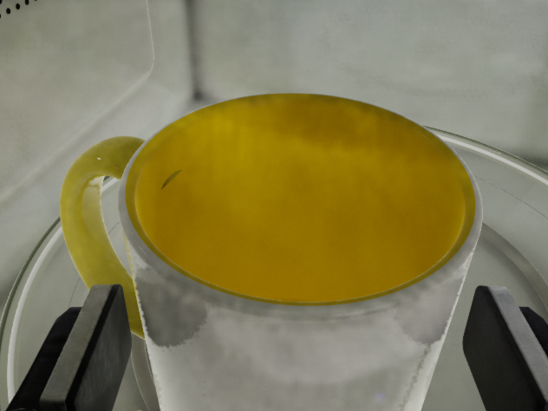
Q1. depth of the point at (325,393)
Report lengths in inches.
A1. approximately 4.4 inches

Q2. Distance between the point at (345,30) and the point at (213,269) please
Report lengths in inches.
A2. approximately 7.3 inches

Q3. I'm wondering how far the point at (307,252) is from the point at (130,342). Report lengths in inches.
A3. approximately 2.9 inches

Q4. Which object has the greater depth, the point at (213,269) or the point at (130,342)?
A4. the point at (213,269)

